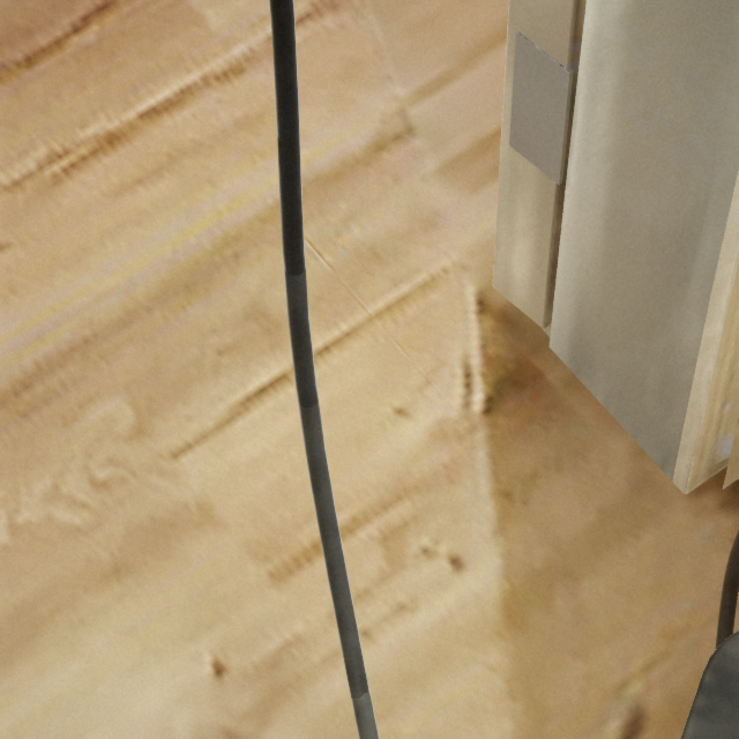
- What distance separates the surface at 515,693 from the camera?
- 4.6 feet
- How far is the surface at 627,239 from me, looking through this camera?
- 4.4 feet
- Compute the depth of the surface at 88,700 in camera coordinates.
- 4.7 feet
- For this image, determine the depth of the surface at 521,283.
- 4.9 feet
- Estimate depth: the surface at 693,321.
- 4.4 feet
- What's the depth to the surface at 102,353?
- 5.0 feet
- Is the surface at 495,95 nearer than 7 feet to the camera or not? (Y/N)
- Y
